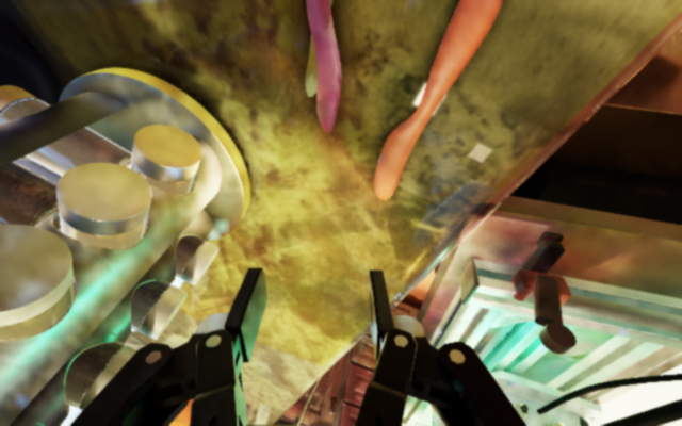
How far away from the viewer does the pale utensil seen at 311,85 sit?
around 8.9in
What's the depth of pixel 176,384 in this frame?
around 4.2in
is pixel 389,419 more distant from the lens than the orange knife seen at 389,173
no
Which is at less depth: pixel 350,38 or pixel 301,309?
pixel 350,38
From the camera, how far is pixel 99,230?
around 6.4in
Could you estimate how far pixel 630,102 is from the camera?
around 38.1in
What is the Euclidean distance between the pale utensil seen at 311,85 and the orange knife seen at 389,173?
around 3.8in
